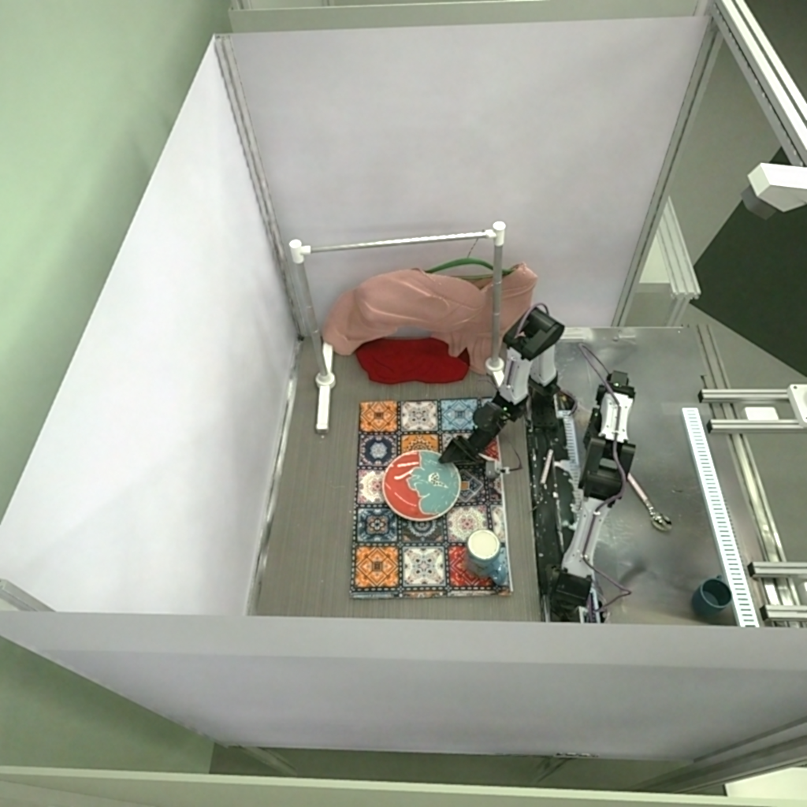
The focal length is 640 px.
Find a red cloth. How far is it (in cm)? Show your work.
Location: (429, 362)
Edge pixels: (358, 361), (469, 360)
Apparent span = √((469 - 358)² + (361 - 360)²) = 111 px
True span ≈ 35.0 cm
Distance from the camera = focal length × true span / apparent span = 640 × 35.0 / 111 = 201.8 cm
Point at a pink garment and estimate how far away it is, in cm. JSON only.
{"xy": [355, 314], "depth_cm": 193.8}
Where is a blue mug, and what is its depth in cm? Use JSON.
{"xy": [481, 555], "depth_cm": 151.6}
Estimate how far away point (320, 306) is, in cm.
204.7
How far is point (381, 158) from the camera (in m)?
1.606
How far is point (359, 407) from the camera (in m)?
1.926
